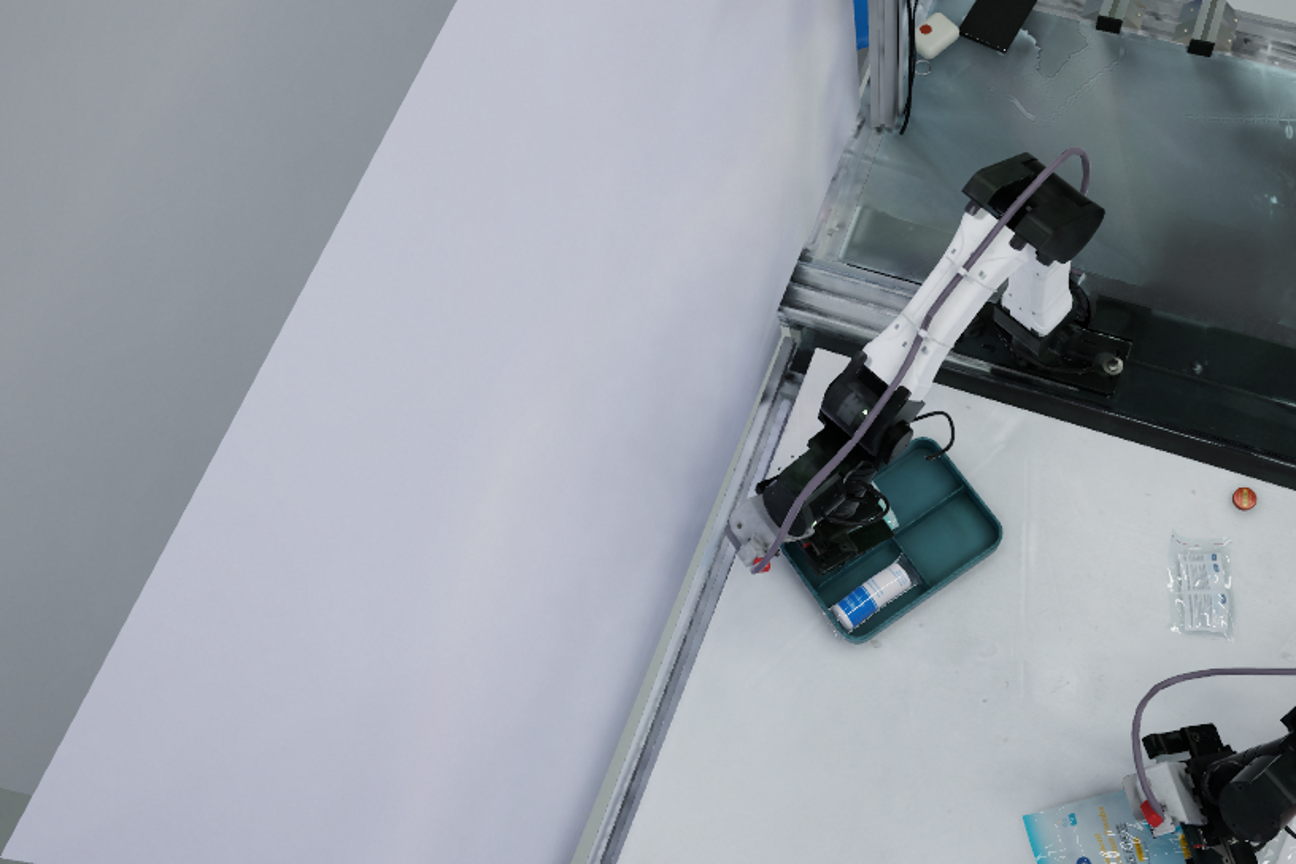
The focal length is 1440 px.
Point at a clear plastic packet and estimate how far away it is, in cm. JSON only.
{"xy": [1188, 593], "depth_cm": 157.0}
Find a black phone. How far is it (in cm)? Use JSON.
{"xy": [1002, 24], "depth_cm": 187.8}
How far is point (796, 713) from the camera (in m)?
1.55
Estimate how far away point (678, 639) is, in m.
1.65
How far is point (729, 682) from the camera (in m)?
1.57
